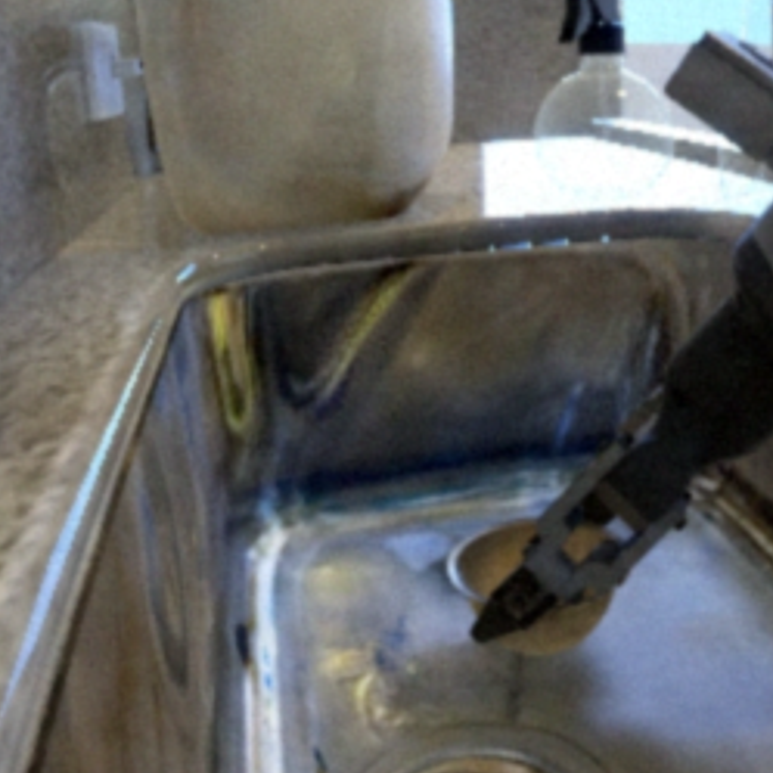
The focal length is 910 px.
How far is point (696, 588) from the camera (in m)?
0.47
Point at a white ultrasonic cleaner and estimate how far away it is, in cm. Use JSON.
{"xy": [253, 82], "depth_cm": 50.3}
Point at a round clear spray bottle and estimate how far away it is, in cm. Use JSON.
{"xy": [585, 141], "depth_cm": 56.9}
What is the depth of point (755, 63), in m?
0.27
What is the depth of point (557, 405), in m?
0.59
